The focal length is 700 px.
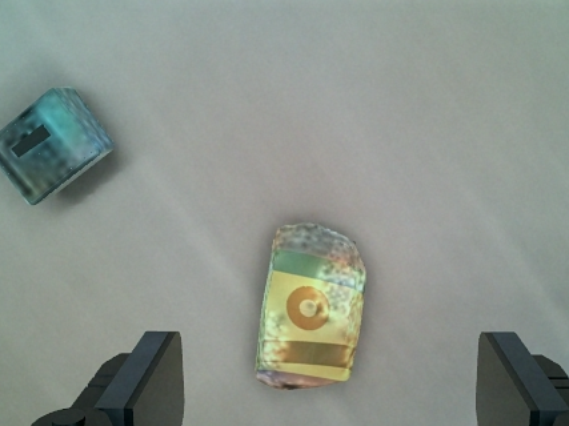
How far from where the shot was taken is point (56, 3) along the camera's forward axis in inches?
9.81

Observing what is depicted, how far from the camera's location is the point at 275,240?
25.7cm

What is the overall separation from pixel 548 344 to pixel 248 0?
169 mm

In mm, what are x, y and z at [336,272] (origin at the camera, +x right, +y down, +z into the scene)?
(19, 21, 252)

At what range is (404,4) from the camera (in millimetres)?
242

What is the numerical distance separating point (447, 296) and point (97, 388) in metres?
0.16

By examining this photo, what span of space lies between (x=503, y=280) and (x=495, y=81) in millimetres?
74

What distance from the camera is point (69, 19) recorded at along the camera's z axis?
250 millimetres

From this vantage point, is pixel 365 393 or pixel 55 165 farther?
pixel 365 393

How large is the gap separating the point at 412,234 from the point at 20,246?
5.81 inches

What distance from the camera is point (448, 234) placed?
0.848ft

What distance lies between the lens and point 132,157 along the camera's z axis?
0.26 metres

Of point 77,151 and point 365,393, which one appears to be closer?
point 77,151

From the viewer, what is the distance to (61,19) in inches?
9.85

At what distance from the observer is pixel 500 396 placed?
0.13m

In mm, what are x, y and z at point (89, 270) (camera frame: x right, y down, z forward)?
(-74, 22, 269)
